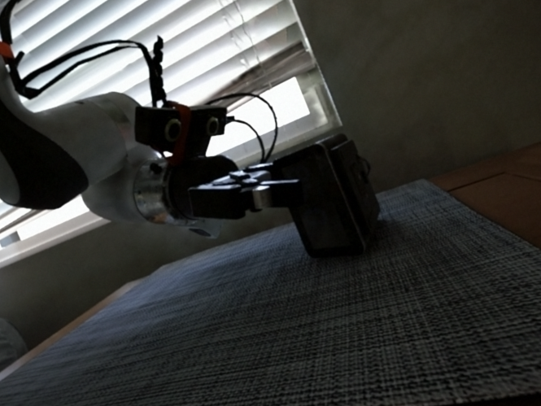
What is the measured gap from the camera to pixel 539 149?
1.057ft

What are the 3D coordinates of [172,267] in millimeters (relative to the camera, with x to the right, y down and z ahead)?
(-160, 98, 496)

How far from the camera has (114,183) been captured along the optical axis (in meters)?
0.371

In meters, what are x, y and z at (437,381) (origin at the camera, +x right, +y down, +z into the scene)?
(0.060, 0.063, 0.117)

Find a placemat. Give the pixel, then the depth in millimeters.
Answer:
(522, 327), 122 millimeters

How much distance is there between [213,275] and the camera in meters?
0.362

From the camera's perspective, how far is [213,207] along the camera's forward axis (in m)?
0.259

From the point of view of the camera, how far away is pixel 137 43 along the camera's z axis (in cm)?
26.9

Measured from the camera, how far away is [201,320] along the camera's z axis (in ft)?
0.832

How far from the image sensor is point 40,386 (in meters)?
0.258

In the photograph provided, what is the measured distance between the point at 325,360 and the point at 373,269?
0.281ft

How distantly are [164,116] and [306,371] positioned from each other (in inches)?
10.19

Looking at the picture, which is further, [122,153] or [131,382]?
[122,153]

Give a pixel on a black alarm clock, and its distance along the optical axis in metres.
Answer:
(325, 233), 0.262 metres

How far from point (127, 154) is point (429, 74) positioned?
1.452 ft

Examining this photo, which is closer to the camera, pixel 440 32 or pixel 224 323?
pixel 224 323

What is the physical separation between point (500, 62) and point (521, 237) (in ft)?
1.197

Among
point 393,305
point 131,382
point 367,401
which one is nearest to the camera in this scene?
point 367,401

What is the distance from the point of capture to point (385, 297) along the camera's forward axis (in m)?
0.180
